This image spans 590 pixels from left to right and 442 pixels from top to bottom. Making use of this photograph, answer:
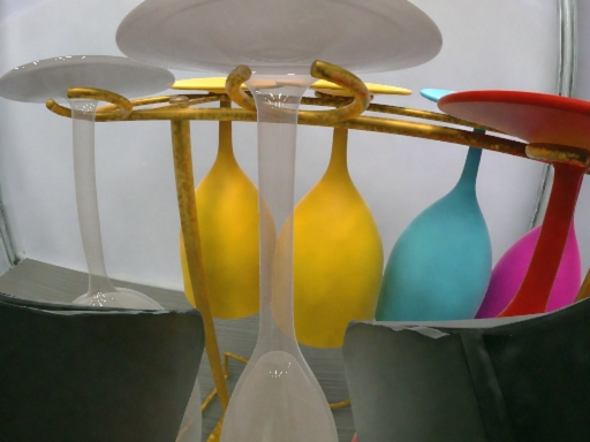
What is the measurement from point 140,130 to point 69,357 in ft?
1.652

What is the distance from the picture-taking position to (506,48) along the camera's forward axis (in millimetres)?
347

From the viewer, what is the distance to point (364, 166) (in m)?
0.445

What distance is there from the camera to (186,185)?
15.3cm

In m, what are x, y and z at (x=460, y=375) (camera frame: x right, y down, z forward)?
(0.015, 0.014, 0.022)

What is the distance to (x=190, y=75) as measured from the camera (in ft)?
1.336

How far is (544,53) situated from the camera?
0.336 meters

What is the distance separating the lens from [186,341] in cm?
6.8

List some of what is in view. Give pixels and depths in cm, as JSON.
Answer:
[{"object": "red wine glass", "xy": [561, 123], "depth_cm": 3.6}, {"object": "gold wine glass rack", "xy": [199, 289], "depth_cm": 18.2}]

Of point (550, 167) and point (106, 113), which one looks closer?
point (106, 113)

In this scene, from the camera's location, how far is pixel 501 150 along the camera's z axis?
0.070 m

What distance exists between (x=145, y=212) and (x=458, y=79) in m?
0.563

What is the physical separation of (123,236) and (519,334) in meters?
0.616

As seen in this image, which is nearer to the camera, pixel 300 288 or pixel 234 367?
pixel 300 288

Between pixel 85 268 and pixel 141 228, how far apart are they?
21.5cm

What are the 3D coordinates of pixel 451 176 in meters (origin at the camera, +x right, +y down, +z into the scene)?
(0.249, -0.071, 0.439)

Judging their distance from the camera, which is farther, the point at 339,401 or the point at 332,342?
the point at 339,401

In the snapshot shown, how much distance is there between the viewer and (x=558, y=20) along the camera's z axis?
0.300m
